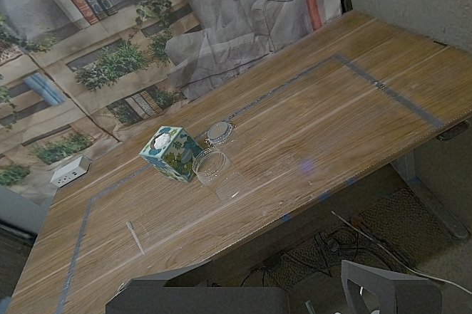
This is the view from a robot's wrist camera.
From the fingertips, the distance to the surface at [257, 226] comes to 449 millimeters.
